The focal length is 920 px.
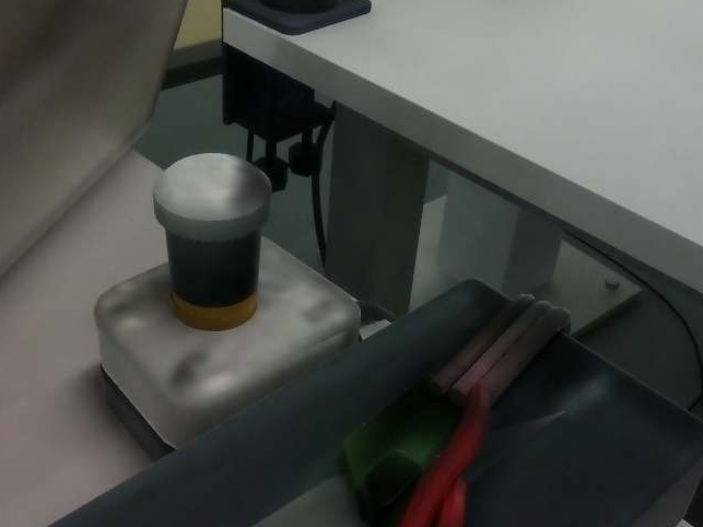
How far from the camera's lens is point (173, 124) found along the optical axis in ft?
6.535

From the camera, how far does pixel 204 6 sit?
72.8 cm

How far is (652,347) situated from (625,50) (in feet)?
3.397

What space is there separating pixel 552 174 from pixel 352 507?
232 mm

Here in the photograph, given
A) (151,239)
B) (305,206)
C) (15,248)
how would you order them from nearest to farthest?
(15,248) < (151,239) < (305,206)

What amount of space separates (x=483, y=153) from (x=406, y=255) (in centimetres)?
22.3

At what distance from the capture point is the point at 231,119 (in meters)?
0.626

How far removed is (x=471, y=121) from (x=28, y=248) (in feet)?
0.744

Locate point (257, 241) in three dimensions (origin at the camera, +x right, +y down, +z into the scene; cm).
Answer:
(-3.1, -0.7, 30.4)

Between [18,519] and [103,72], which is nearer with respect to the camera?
[18,519]

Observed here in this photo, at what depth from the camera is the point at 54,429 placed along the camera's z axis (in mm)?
337

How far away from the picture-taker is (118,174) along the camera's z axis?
0.477 meters

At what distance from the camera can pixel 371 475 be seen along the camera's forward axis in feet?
0.837

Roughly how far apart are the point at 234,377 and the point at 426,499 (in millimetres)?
83

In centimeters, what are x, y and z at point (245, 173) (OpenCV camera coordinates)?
(-3.4, -2.9, 29.7)

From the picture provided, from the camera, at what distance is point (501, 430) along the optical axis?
0.953 feet

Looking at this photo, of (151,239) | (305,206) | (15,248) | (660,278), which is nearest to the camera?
(15,248)

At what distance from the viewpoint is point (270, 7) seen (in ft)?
1.842

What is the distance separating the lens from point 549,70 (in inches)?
21.01

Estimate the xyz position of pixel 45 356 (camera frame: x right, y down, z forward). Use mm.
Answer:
(-121, 37, 366)

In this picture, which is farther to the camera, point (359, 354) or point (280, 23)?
point (280, 23)

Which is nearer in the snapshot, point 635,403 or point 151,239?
point 635,403

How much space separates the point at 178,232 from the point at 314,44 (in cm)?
28.0
